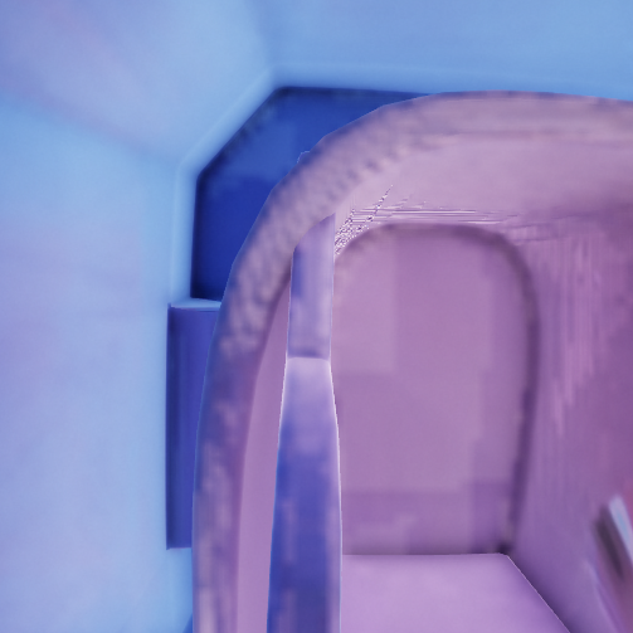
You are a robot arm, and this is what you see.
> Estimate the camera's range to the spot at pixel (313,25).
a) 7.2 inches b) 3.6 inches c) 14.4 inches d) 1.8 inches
a) 7.2 inches
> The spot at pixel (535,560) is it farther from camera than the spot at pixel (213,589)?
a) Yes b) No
a) Yes
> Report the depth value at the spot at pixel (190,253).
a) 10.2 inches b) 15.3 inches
a) 10.2 inches
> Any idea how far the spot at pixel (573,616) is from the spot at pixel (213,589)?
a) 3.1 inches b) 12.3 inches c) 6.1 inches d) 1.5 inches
c) 6.1 inches
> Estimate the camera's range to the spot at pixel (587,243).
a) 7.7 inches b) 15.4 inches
a) 7.7 inches
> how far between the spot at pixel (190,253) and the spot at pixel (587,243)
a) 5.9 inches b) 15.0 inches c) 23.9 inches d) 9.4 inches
a) 5.9 inches
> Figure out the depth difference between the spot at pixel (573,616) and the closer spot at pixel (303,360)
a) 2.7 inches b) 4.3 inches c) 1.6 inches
b) 4.3 inches
